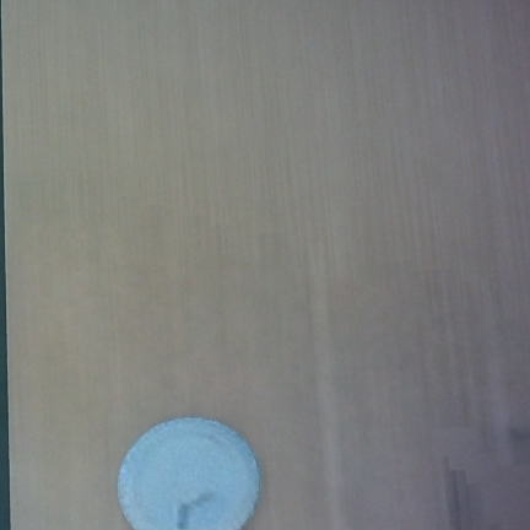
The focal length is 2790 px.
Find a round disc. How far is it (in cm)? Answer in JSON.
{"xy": [203, 483], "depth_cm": 151.9}
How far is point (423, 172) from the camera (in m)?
1.59
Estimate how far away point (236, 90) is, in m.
1.62
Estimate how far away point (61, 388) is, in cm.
155.7
